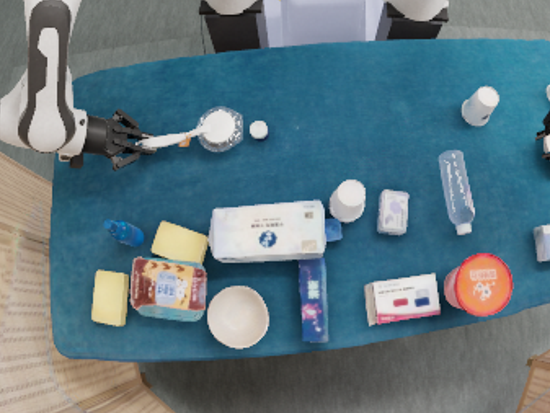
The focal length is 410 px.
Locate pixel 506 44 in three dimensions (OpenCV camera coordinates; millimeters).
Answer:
(616, -436, 921)

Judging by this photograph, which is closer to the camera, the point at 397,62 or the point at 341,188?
the point at 341,188

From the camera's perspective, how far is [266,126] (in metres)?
0.890

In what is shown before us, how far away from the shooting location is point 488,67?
908 mm

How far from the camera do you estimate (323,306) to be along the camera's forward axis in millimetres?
771

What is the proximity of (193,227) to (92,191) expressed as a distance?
0.271m

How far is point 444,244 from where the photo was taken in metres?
0.818

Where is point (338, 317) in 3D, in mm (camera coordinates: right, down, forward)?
(122, 225, 803)

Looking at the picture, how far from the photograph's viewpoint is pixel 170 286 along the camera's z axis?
756 millimetres

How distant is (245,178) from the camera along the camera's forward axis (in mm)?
887

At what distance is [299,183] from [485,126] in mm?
466

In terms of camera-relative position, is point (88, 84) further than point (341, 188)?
Yes

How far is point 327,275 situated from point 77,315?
568 mm

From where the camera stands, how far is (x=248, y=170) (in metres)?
0.891

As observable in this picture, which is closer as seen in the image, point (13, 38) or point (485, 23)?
point (485, 23)

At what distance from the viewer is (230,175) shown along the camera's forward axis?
2.926 ft

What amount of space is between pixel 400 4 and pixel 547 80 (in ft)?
1.491
